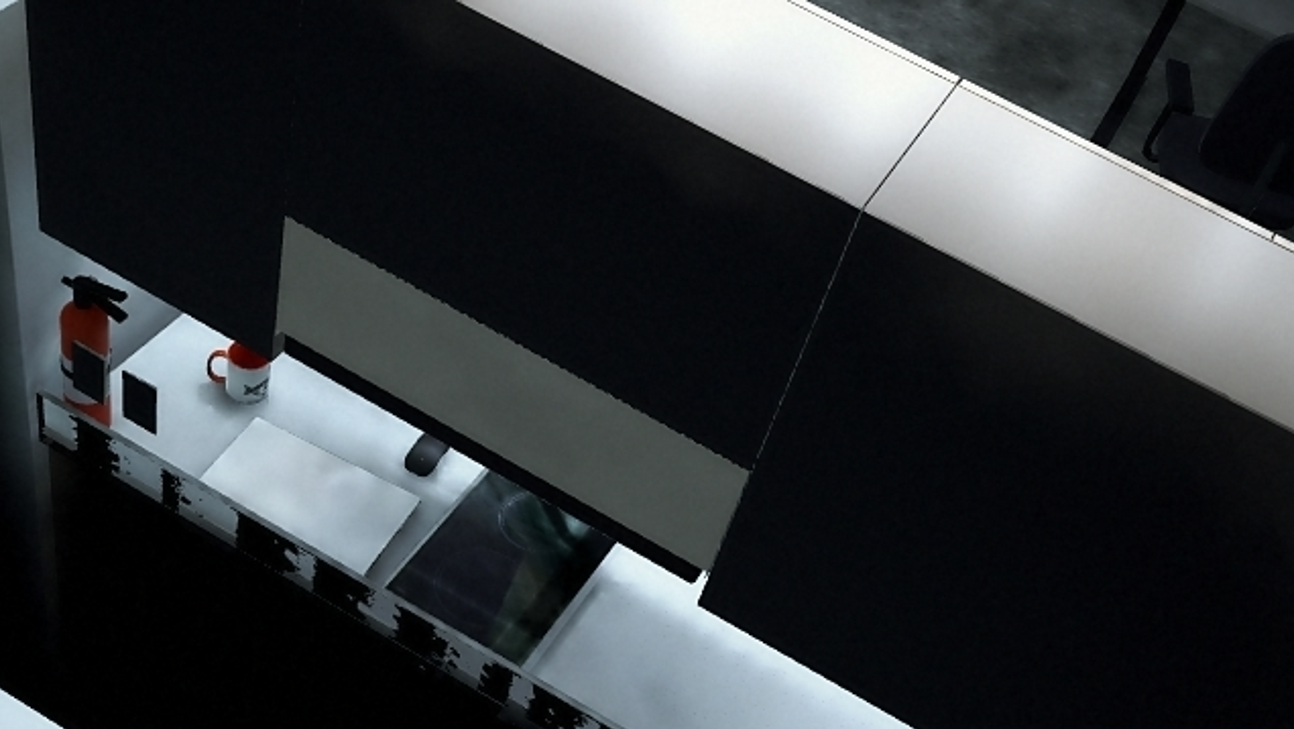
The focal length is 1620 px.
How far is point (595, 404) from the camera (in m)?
2.24
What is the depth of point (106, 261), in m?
2.56
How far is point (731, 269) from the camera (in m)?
1.98
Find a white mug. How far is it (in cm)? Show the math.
Location: (251, 385)
Endpoints: (209, 356), (268, 390)
Size in pixels = √((268 − 209)² + (390 − 356)²) = 68 px
True size ≈ 12.5 cm
Distance from the camera = focal length × true size ÷ size in pixels = 1620 × 12.5 ÷ 68 = 297.8 cm
